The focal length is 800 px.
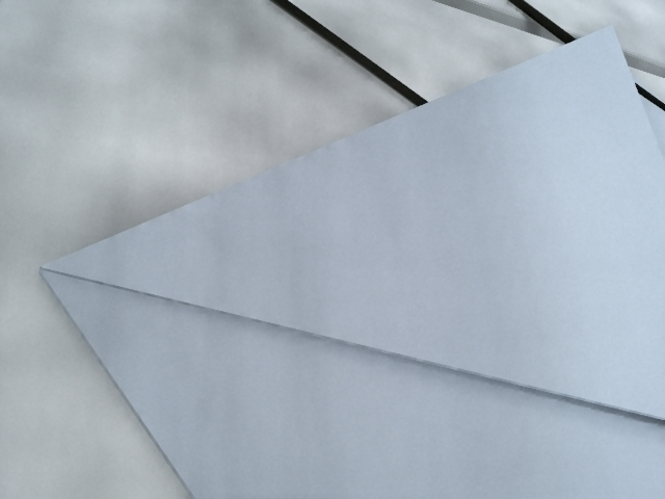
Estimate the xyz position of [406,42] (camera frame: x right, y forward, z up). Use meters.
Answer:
(0.031, 0.336, 0.088)

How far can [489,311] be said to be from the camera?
245mm

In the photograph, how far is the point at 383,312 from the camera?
0.231m

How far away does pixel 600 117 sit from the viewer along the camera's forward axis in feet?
1.089

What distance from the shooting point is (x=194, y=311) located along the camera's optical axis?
213 mm

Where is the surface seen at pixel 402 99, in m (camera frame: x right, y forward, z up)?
(0.027, 0.310, 0.058)

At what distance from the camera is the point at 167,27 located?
11.31 inches

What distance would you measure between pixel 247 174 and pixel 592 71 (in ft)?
0.595

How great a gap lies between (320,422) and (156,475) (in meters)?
0.044

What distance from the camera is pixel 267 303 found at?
0.220m

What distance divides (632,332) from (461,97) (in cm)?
11.0

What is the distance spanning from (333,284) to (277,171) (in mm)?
44

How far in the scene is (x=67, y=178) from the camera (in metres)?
0.229

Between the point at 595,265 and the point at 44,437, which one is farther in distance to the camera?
the point at 595,265

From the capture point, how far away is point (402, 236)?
253mm

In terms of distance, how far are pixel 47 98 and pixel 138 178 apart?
1.57 inches

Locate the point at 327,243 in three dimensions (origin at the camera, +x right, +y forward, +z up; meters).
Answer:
(-0.001, 0.241, 0.002)

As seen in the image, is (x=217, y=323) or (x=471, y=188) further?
(x=471, y=188)

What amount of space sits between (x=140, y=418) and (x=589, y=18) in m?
0.326

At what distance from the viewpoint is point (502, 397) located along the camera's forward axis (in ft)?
0.761

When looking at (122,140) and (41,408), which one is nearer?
(41,408)

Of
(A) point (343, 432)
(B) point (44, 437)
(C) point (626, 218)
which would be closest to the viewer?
(B) point (44, 437)

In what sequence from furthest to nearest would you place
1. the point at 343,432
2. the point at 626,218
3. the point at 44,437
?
the point at 626,218 > the point at 343,432 > the point at 44,437
